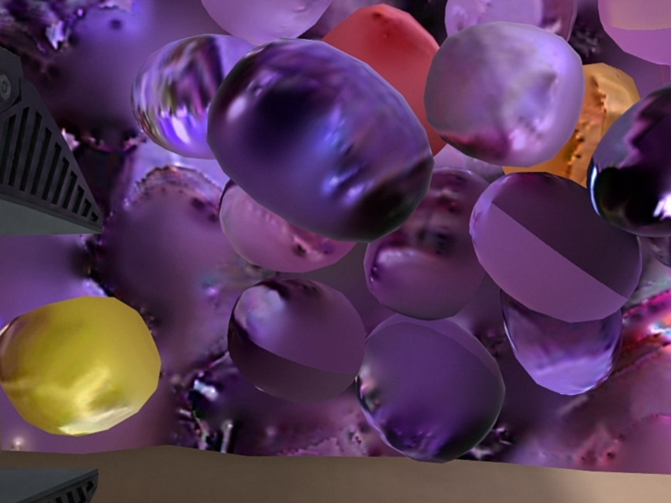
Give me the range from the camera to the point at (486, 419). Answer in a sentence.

From where the picture was taken, the point at (486, 419) is about 23.5 cm away.

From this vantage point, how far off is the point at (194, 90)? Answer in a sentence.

The distance from the camera to the point at (194, 90) is 20.6 cm.

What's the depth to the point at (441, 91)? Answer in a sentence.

The camera sees the point at (441, 91) at a depth of 18.9 cm.

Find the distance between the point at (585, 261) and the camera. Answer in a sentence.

The point at (585, 261) appears at a camera distance of 19.3 cm.

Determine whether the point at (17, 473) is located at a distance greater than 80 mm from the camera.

Yep

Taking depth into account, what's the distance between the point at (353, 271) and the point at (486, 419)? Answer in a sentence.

The distance from the point at (353, 271) to the point at (486, 419) is 5.8 cm.

